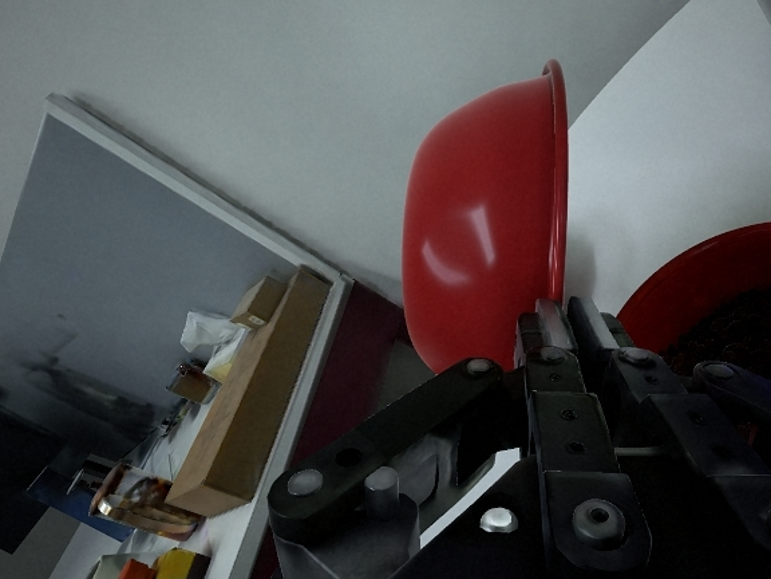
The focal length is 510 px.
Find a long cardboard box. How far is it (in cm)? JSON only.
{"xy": [276, 346], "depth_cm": 92.1}
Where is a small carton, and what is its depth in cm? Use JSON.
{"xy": [260, 307], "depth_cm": 99.1}
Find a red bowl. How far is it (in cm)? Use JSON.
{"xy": [510, 154], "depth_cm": 17.1}
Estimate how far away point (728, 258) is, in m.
0.29
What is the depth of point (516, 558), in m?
0.07
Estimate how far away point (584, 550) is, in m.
0.06
